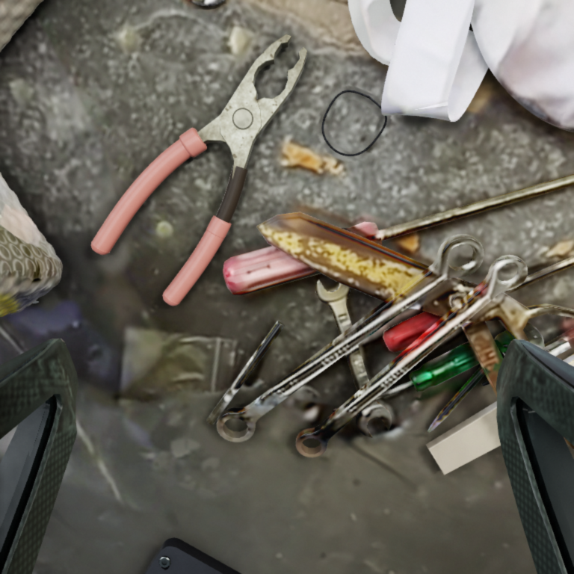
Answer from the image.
### Determine whether the ring spanner @ (439,329) is located at a distance greater than 0.2 meters from the camera. True or false?
True.

### Would you say the green screwdriver @ (453,357) sits under 0.2 meters away from the camera? True or false?
False.

### Estimate the true distance between the pink handled pliers @ (245,113) and the green screwdriver @ (453,357). Use a full sentence.
A string stretched from the pink handled pliers @ (245,113) to the green screwdriver @ (453,357) would measure 0.226 meters.

### the depth at the beige flat bar @ (473,430)? Use a full sentence.
The camera is separated from the beige flat bar @ (473,430) by 0.349 meters.

### Please tell me the depth of the pink handled pliers @ (245,113) as seen from the camera. Use a full sentence.
The distance between the lens and the pink handled pliers @ (245,113) is 0.311 meters.

### What distance separates the spot at pixel (309,28) from the camera? Use a full sentence.
Judging by eye, the spot at pixel (309,28) is 0.315 meters from the camera.

### Camera distance of the spot at pixel (125,154)? Use a full sentence.
The depth of the spot at pixel (125,154) is 0.328 meters.

